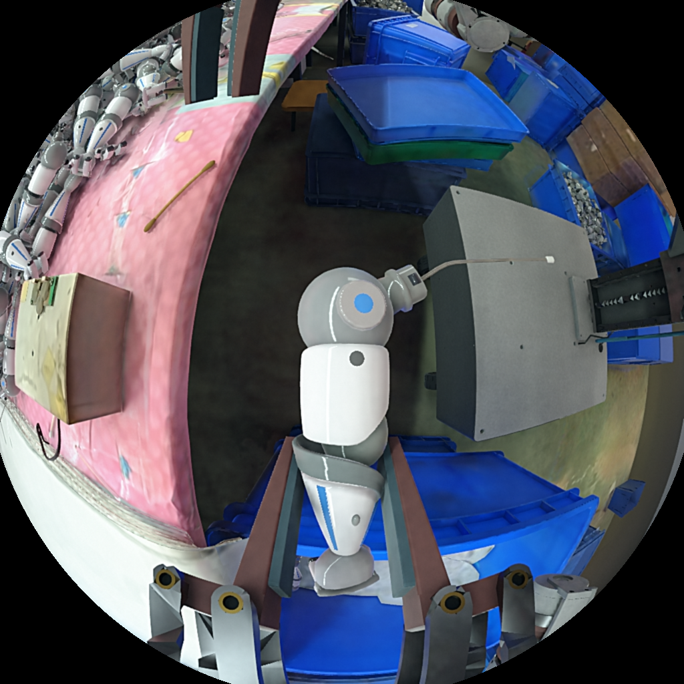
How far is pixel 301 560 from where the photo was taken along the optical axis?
43.9 cm

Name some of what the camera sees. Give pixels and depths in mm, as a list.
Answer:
- white sheet (167, 537): 114 mm
- blue bin (435, 111): 449 mm

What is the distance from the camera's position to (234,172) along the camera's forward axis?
166 mm

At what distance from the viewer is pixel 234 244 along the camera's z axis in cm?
81.8

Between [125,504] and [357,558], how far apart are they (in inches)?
8.25

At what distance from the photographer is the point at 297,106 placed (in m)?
0.702

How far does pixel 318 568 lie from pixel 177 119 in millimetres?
378

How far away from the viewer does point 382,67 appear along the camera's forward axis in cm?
42.1

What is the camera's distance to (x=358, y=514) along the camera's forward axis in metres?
0.070

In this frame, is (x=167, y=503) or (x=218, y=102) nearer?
(x=167, y=503)

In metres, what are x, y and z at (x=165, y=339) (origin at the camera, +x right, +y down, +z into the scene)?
(-0.116, -0.002, 0.134)

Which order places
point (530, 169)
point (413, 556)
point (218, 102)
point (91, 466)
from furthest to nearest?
point (530, 169) > point (218, 102) > point (91, 466) > point (413, 556)

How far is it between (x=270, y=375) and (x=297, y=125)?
116.7 cm

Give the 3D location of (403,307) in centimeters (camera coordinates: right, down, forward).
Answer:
(2.3, -1.3, 9.0)

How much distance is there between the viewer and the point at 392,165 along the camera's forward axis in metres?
0.620

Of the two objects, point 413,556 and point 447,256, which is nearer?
point 413,556

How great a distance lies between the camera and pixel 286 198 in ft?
2.746

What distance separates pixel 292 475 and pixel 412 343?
795mm
